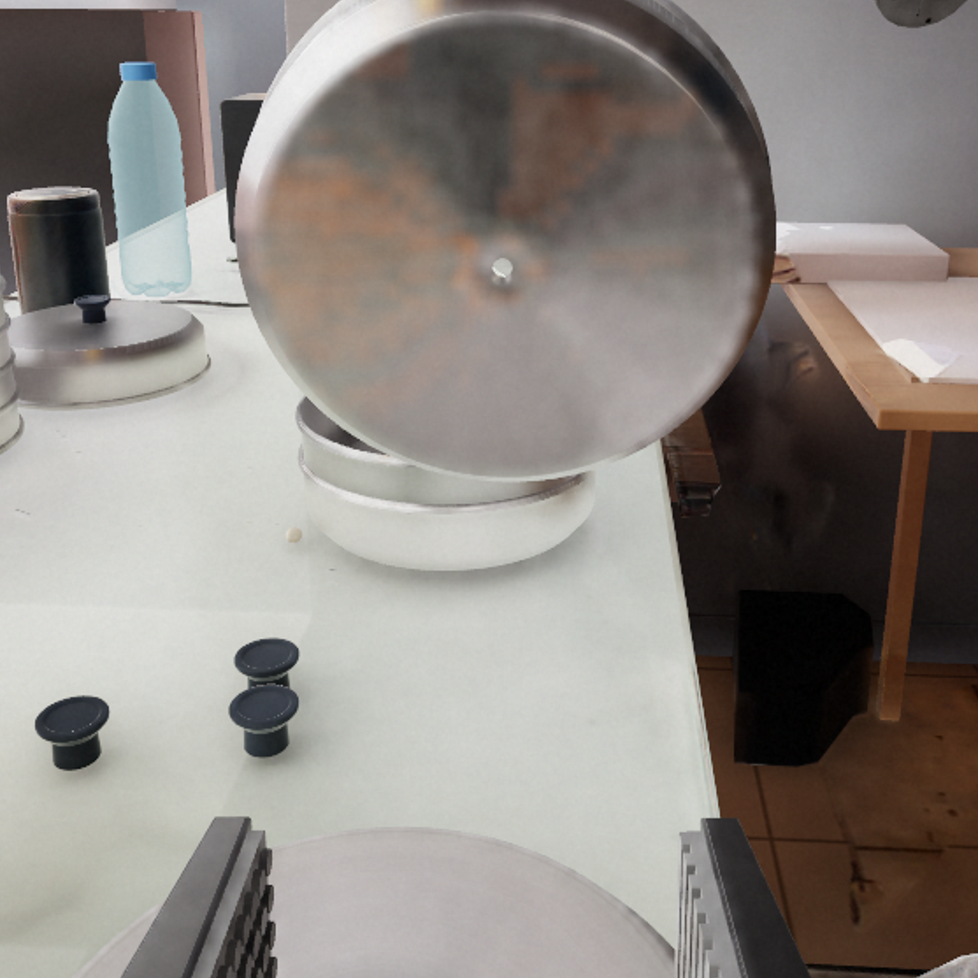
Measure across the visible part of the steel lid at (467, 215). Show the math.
Actual size ≈ 14.4 cm
Edges: (235, 215), (775, 215)
Size in the image = 775 - 235 = 540 px
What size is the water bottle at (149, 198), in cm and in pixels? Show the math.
Actual size ≈ 19.1 cm
Edges: (138, 81), (159, 296)
Size in the image = √((159 - 138)² + (296 - 81)²) = 216 px
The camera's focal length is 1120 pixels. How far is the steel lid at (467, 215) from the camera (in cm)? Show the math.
Distance = focal length · actual size / size in the image = 1120 · 14.4 / 540 = 29.9 cm
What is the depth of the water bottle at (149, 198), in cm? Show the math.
Distance = focal length · actual size / size in the image = 1120 · 19.1 / 216 = 99.0 cm
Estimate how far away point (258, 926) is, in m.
0.136
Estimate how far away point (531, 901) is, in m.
0.253
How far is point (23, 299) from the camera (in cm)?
89.8
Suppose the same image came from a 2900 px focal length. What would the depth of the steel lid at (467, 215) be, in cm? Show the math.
Distance = focal length · actual size / size in the image = 2900 · 14.4 / 540 = 77.3 cm
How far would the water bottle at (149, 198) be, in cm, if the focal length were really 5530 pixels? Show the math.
Distance = focal length · actual size / size in the image = 5530 · 19.1 / 216 = 489.0 cm
